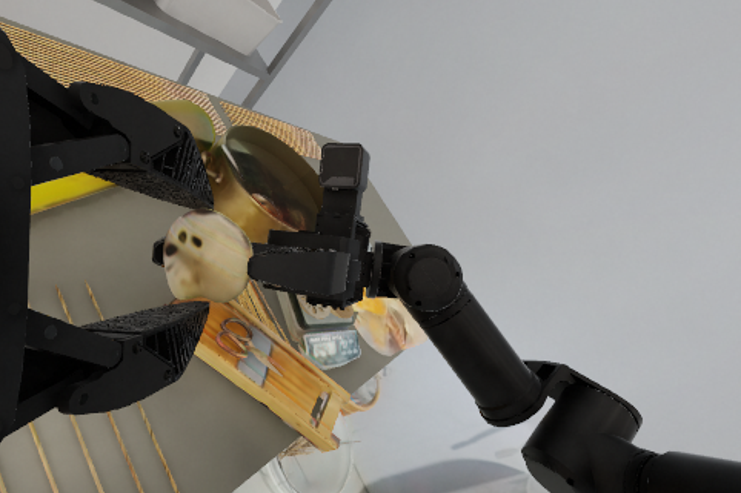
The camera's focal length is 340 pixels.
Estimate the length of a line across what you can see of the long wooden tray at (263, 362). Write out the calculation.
Real span ≈ 9.3 cm
Edge pixels: (242, 389), (282, 339)
Apparent span = sqrt((282 - 242)^2 + (389 - 339)^2) = 64 px
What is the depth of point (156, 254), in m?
0.197
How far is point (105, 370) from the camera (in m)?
0.109
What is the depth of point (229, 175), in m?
0.607
